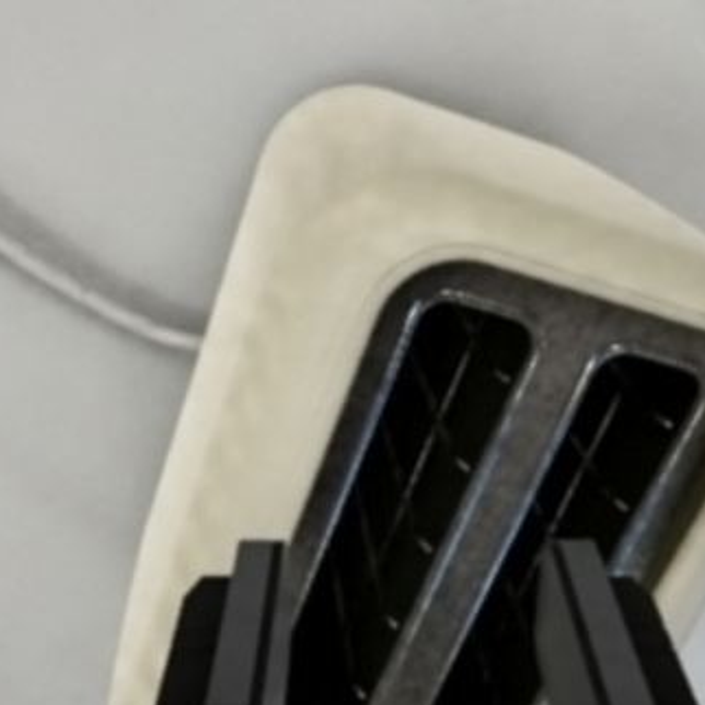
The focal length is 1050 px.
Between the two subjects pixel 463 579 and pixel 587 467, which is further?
pixel 587 467

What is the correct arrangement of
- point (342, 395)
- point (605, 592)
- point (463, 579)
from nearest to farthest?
point (605, 592) < point (342, 395) < point (463, 579)

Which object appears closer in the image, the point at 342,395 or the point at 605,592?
the point at 605,592

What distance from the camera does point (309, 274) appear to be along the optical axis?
21.2cm

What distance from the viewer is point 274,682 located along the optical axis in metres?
0.136

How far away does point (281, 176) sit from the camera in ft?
0.879

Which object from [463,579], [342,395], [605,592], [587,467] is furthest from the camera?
[587,467]

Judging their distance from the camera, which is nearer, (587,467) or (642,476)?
(642,476)

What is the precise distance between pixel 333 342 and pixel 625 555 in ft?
0.315

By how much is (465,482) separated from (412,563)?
0.108 feet

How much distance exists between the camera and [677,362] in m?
0.232

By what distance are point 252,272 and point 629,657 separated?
0.477 feet

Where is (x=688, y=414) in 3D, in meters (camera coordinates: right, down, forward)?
(0.078, 0.014, 0.241)

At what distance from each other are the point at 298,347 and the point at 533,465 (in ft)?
0.213

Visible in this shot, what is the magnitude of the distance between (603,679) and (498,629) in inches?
7.52

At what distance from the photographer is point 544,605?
0.502ft

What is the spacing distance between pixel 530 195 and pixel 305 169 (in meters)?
0.058

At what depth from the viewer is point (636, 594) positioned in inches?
5.70

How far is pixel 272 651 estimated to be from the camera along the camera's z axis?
0.133 meters

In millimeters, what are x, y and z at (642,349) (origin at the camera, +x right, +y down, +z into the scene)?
(64, -1, 230)

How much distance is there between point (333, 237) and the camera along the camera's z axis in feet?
0.689

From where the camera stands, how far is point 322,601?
13.11 inches

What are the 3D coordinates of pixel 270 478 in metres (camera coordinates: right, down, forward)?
(-0.018, 0.027, 0.226)
